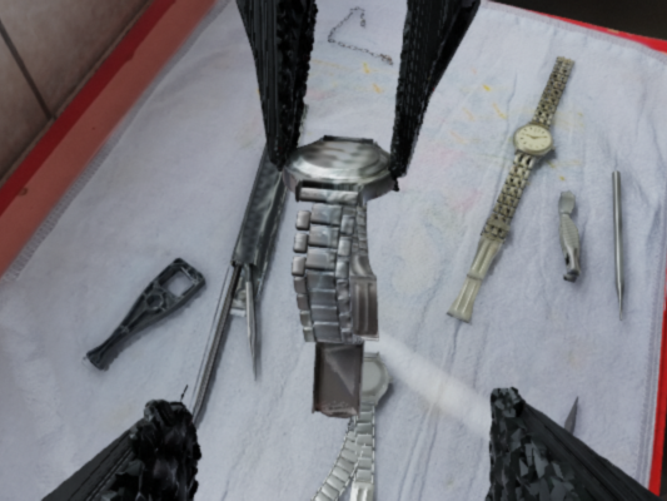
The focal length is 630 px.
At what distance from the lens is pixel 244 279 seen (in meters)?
0.37

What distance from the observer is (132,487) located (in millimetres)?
71

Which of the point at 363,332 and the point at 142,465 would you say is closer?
the point at 142,465

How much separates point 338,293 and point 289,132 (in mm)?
55

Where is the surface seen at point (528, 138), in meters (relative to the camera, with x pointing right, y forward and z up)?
(0.132, 0.425, 0.076)

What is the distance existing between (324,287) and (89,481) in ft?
0.38

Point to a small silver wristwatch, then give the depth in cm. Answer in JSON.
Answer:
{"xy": [373, 366], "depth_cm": 33.7}

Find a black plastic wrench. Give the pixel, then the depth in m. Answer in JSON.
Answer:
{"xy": [135, 317], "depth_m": 0.355}

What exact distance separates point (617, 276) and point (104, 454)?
35.3 cm

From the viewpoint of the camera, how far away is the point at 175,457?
8.9cm

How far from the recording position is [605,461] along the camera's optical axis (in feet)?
0.23

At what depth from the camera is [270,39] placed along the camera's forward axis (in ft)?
0.60

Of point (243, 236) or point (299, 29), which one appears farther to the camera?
point (243, 236)

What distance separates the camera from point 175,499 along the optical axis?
9.0 centimetres

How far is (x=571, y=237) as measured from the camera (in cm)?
38.3

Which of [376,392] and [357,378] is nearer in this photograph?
[357,378]

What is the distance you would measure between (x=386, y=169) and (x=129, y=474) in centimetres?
13.6

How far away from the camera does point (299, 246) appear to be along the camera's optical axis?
18.0 cm

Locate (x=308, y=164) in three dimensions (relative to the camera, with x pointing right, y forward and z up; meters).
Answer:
(-0.008, 0.191, 0.026)

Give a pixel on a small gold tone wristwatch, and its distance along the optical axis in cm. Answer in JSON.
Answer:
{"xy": [536, 139], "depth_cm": 42.5}
